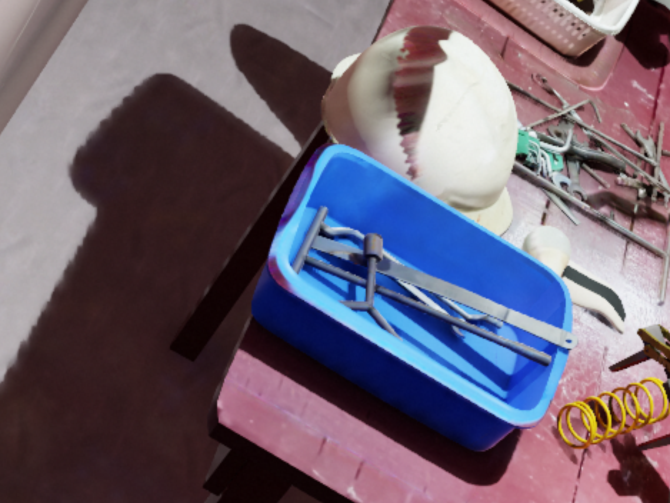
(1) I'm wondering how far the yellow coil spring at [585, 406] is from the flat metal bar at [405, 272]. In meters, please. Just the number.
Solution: 0.25
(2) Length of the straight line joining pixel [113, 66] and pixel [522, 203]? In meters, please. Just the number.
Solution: 1.58
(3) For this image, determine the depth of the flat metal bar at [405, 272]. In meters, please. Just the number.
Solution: 2.03
